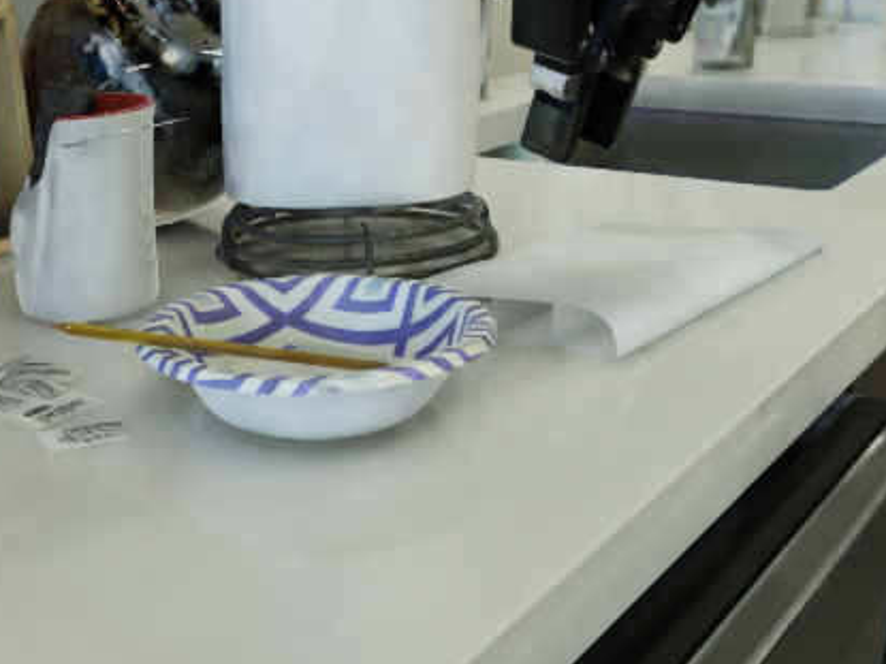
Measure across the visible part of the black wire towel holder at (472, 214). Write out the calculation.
Physical size ≈ 16.4 cm
Opposite edges: (218, 247), (494, 232)
Apparent size = sqrt((494 - 218)^2 + (247 - 232)^2) = 276 px
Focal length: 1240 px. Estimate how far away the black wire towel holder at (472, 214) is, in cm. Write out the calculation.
Distance from the camera = focal length * physical size / apparent size = 1240 * 16.4 / 276 = 73.7 cm
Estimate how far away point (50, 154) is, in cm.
61.9
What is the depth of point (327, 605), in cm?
38.3
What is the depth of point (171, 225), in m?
0.854
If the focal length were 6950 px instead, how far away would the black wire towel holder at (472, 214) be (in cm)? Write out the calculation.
Distance from the camera = focal length * physical size / apparent size = 6950 * 16.4 / 276 = 413.0 cm
